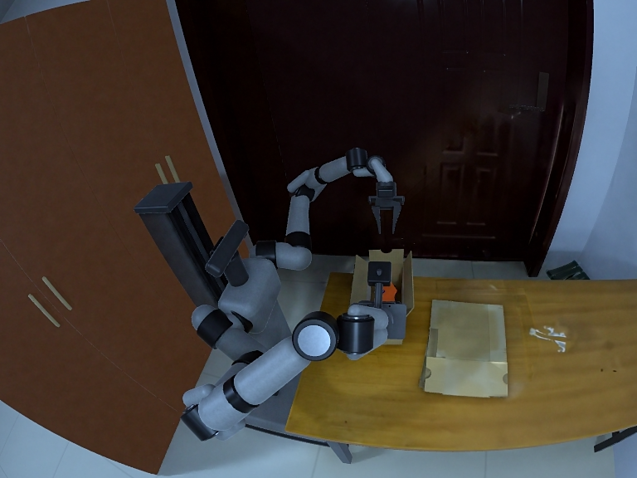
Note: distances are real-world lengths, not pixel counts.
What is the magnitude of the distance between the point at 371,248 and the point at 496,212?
89.3 cm

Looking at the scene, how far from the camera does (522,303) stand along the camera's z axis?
77.9 cm

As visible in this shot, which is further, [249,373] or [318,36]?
[318,36]

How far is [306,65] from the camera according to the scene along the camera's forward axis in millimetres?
1361

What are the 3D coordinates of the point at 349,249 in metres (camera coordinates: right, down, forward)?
(0.223, 0.074, 2.143)

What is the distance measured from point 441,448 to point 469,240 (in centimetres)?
157.7

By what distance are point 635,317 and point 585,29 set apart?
1.219 meters

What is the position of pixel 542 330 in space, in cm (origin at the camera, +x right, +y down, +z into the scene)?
(66.5, 27.3, 69.1)

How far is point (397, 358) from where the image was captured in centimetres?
74.4

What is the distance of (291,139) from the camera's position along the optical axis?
166.8 centimetres

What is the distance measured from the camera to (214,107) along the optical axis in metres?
1.444

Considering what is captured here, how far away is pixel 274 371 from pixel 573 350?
846mm

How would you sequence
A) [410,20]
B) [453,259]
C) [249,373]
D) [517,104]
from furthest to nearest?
[453,259], [517,104], [410,20], [249,373]

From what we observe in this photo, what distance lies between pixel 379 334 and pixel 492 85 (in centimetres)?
141.2

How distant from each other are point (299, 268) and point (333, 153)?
3.146 ft

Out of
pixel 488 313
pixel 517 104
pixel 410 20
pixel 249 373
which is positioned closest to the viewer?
pixel 249 373

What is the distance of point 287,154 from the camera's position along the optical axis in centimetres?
174.4

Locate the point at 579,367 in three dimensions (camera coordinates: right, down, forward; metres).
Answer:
(0.738, 0.363, 0.565)

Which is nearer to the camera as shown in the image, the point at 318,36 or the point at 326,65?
the point at 318,36

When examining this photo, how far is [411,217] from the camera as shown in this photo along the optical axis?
6.053 ft

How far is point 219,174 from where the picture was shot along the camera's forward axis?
5.763 ft

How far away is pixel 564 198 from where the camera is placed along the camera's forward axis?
1279 mm

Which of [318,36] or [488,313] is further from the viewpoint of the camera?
[318,36]
